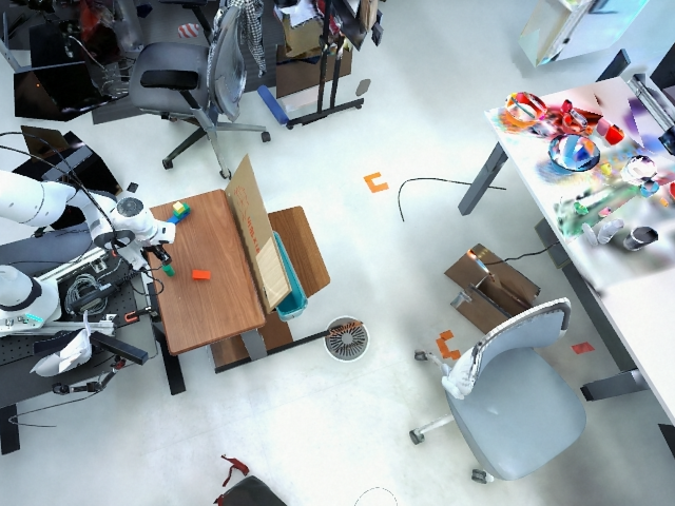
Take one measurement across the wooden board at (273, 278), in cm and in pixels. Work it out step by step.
Real size ≈ 21.7 cm
Edges: (263, 245), (279, 299)
Size in the image = sqrt((279 - 263)^2 + (299 - 245)^2) = 56 px
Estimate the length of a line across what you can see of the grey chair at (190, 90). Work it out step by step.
Real size ≈ 60.7 cm
Edges: (128, 90), (243, 90)
Size in the image = 243 - 128 = 115 px
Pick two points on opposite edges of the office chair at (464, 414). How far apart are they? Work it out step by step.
Real size ≈ 72.9 cm
Edges: (409, 434), (564, 379)
Size in the image = sqrt((564 - 409)^2 + (434 - 379)^2) = 164 px
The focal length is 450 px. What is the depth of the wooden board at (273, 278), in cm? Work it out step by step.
Depth = focal length * real size / size in the image = 450 * 21.7 / 56 = 174.4 cm
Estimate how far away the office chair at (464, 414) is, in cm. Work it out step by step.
Depth = focal length * real size / size in the image = 450 * 72.9 / 164 = 200.0 cm
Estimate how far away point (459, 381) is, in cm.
173.9
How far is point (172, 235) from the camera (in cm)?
141.8
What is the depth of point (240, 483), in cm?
196.0
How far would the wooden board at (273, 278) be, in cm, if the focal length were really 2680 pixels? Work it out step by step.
Depth = focal length * real size / size in the image = 2680 * 21.7 / 56 = 1038.5 cm
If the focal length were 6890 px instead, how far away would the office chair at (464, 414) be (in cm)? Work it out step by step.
Depth = focal length * real size / size in the image = 6890 * 72.9 / 164 = 3062.7 cm
